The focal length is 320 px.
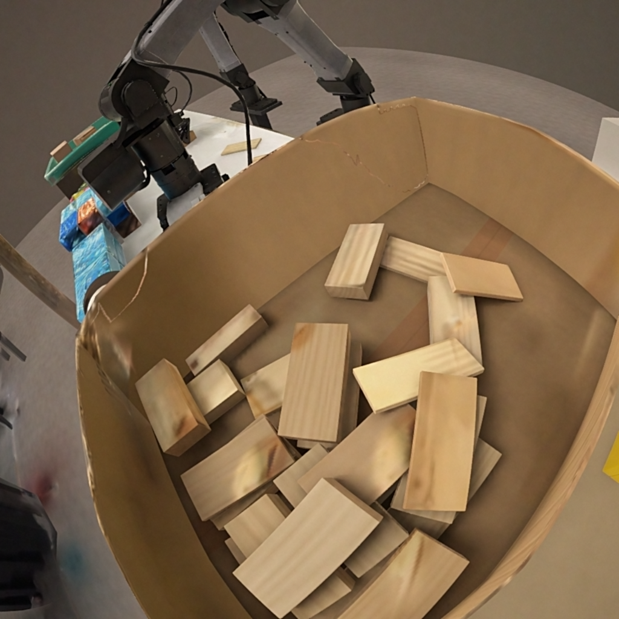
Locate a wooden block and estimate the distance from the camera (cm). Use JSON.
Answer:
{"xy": [165, 392], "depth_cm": 28.8}

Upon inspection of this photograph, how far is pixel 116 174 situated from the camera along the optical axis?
0.292 meters

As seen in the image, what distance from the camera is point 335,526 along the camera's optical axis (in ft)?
0.534

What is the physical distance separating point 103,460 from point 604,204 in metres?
0.497

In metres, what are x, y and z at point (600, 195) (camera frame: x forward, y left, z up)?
(0.203, -0.284, 0.111)

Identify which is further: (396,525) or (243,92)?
(243,92)

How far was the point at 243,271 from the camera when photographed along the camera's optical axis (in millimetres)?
349

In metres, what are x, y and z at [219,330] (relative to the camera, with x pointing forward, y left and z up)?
(0.342, 0.100, -0.023)

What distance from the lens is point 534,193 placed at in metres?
0.285

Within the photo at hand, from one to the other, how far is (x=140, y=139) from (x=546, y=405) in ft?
1.677

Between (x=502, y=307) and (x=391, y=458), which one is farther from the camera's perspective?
(x=502, y=307)

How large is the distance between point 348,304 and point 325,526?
0.231 metres

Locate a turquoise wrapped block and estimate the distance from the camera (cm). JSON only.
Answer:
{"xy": [97, 240], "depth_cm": 50.3}

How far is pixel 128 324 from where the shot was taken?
0.962 ft

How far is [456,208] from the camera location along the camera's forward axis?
1.259 ft

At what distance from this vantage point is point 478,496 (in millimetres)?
208

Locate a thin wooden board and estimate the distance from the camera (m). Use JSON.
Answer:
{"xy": [447, 431], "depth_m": 0.197}

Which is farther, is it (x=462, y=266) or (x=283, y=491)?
(x=462, y=266)

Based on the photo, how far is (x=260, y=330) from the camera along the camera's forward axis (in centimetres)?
35.0

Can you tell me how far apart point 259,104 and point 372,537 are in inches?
40.59
